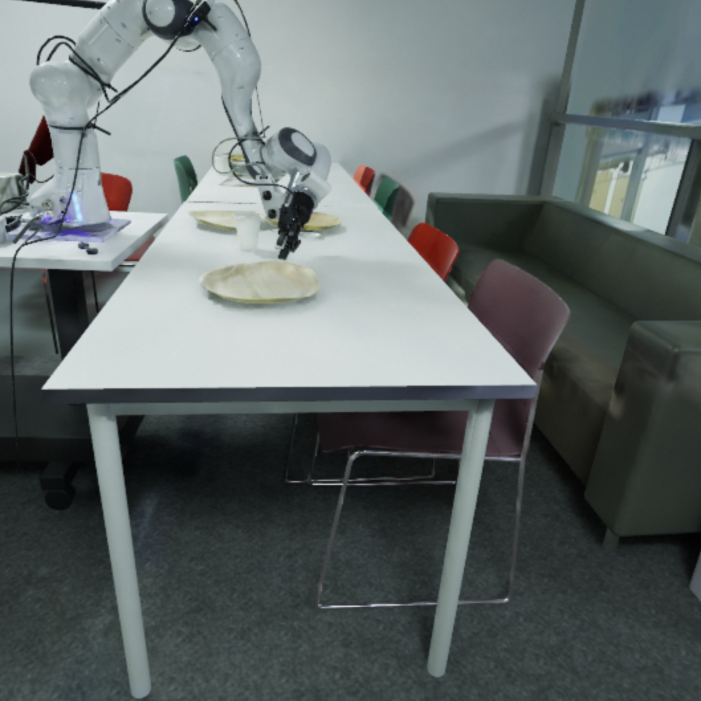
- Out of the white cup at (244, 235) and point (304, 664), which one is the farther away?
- I think the white cup at (244, 235).
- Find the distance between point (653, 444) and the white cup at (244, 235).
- I'd say 1.15 m.
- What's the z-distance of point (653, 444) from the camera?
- Maybe 1.39 m.
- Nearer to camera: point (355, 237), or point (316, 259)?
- It looks like point (316, 259) is nearer.
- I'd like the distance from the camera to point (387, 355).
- Depth: 0.98 m.
